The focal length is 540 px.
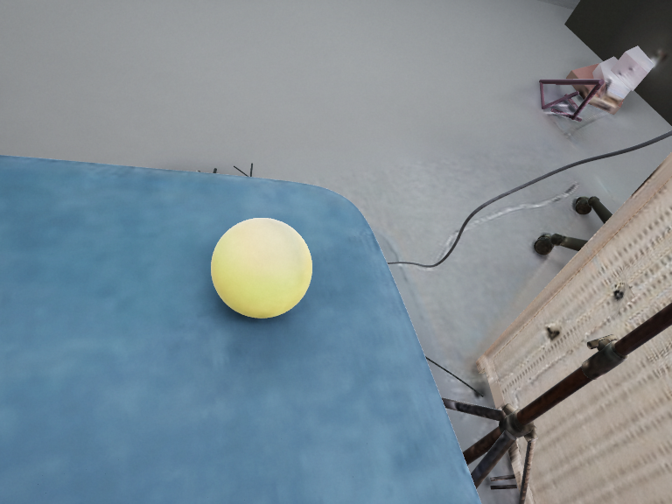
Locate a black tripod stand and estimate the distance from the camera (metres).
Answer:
[608,346], 0.640 metres

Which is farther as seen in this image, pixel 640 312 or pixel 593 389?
pixel 593 389

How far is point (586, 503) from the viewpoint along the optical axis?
3.225 feet

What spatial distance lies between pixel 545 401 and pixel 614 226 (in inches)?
16.89

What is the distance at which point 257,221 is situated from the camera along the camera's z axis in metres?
0.33

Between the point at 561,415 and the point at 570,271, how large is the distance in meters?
0.28

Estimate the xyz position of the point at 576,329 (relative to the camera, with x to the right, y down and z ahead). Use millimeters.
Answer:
(470, 152, 1061)

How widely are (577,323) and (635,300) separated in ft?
0.51

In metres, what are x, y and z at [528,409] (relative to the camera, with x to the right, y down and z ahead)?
(0.269, 0.219, 0.755)

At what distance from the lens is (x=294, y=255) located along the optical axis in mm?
320

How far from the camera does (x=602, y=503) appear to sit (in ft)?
3.12

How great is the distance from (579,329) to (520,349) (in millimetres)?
192

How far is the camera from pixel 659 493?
85.0cm

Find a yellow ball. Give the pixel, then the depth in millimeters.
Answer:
(268, 269), 310 millimeters

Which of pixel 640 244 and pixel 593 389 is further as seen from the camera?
pixel 593 389

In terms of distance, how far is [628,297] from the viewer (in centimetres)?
93.2

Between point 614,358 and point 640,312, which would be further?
point 640,312

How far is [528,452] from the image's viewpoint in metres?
0.82

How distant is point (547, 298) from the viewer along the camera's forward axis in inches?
45.21
